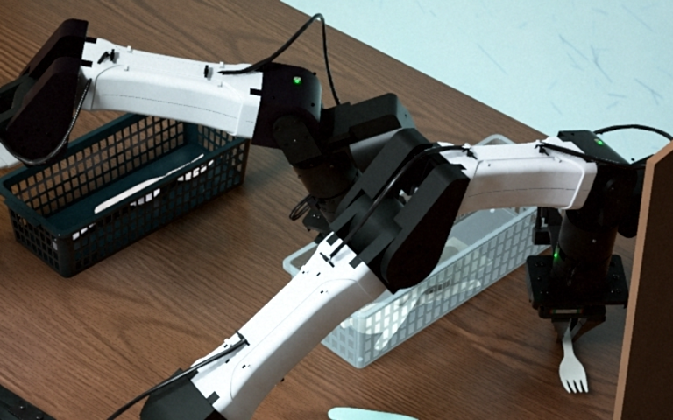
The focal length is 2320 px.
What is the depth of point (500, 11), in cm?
275.3
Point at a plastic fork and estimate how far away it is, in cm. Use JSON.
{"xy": [570, 371], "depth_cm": 246.5}
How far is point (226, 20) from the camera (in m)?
2.979
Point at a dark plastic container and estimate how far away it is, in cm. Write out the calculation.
Location: (146, 218)
Edges: (100, 126), (154, 231)
Size in the image = √((154 − 100)² + (231 − 126)²) = 118 px
True size ≈ 13.8 cm
Distance = focal length × true size / size in the image = 2320 × 13.8 / 118 = 271.3 cm
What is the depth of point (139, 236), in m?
2.629
